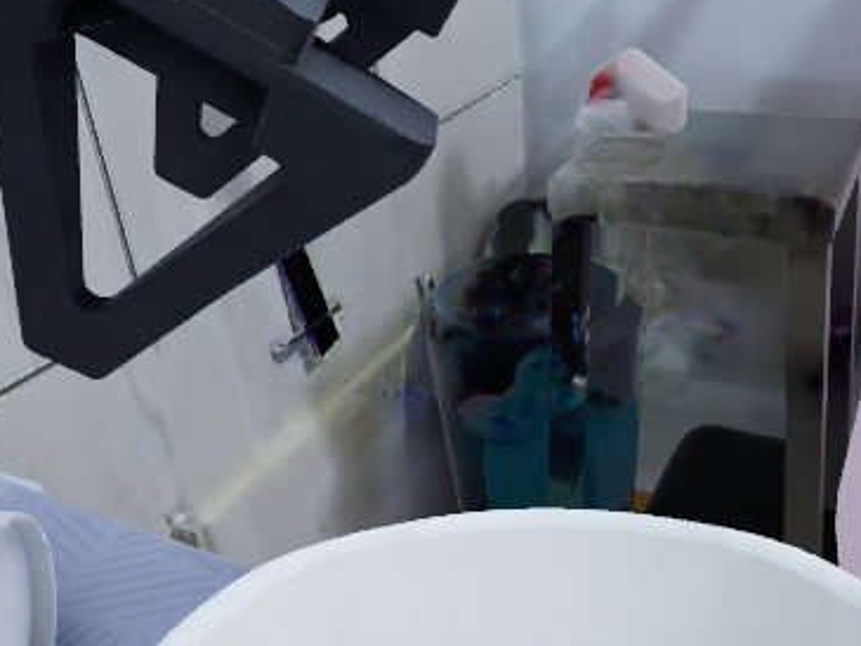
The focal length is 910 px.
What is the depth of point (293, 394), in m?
0.902
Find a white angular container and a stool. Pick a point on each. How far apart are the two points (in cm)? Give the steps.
White angular container: pixel (661, 97), depth ≈ 76.1 cm
Stool: pixel (708, 159), depth ≈ 80.2 cm
Offset across the image ≈ 6.7 cm
Depth offset = 80.2 - 76.1 = 4.1 cm
Distance = √(offset across the image² + depth offset²) = √(6.7² + 4.1²) = 7.9 cm
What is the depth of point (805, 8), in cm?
106.3
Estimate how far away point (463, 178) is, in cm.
115.3
